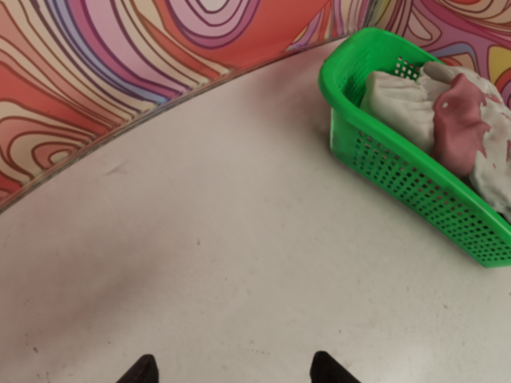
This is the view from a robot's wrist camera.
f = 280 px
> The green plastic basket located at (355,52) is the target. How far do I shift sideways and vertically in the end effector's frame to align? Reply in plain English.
Move 6.2 inches to the right and 6.5 inches up.
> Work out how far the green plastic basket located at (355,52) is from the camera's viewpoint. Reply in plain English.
Approximately 11.9 inches.
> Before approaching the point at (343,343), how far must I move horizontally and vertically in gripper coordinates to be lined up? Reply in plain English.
The sideways and vertical offset from the gripper's axis to the point at (343,343) is 4.0 inches to the right and 4.3 inches down.
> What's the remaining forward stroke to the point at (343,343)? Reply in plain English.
3.9 inches forward.
